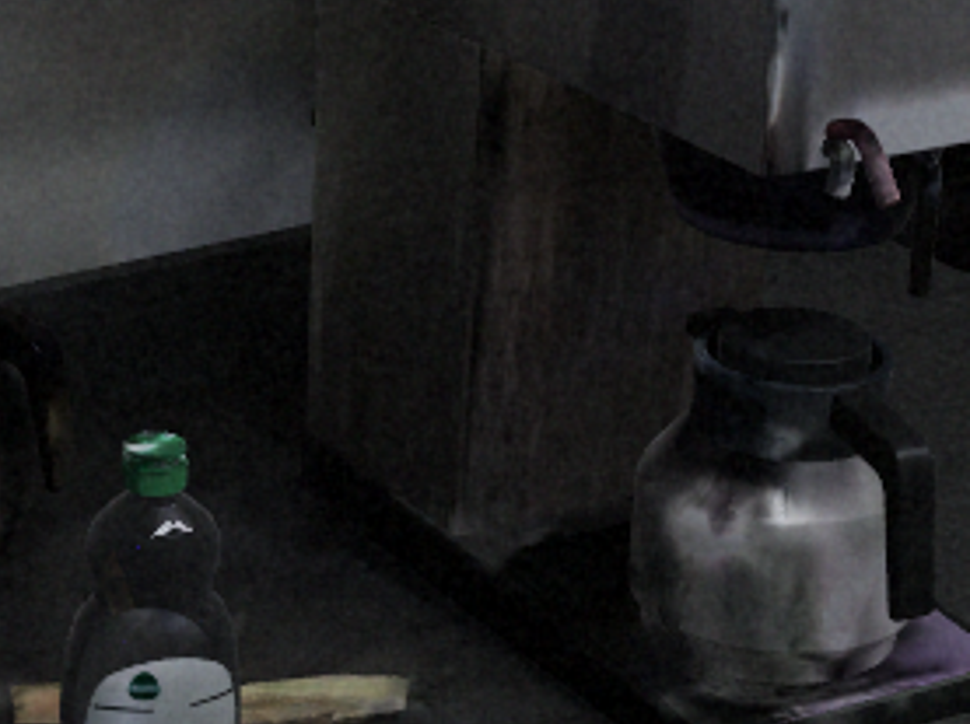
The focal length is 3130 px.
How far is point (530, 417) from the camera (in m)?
1.813
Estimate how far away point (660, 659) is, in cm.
170.2
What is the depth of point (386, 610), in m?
1.817
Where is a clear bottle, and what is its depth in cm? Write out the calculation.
Location: (166, 711)
Edge pixels: (59, 697), (240, 697)
Size in the image = 240 − 59 = 181 px
Actual size ≈ 8.7 cm
Depth = focal length × actual size / size in the image = 3130 × 8.7 / 181 = 150.4 cm
